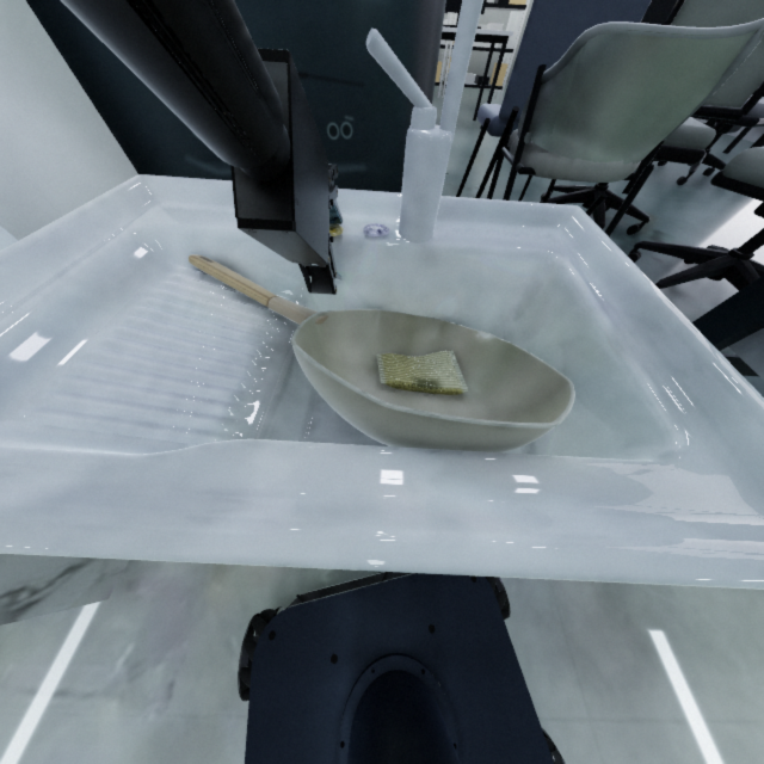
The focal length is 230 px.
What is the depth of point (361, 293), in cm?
38.4
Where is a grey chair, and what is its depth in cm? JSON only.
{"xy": [586, 106], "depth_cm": 70.1}
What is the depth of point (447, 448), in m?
0.176
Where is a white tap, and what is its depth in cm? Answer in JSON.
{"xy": [432, 143], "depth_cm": 24.7}
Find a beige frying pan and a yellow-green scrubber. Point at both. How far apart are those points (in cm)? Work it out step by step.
Beige frying pan: at (535, 392), depth ≈ 27.9 cm
Yellow-green scrubber: at (406, 375), depth ≈ 34.2 cm
Gap across the image ≈ 15.2 cm
Depth gap = 34.2 − 27.9 = 6.3 cm
Total distance = √(gap across the image² + depth gap²) = √(15.2² + 6.3²) = 16.5 cm
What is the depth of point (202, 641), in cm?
61.1
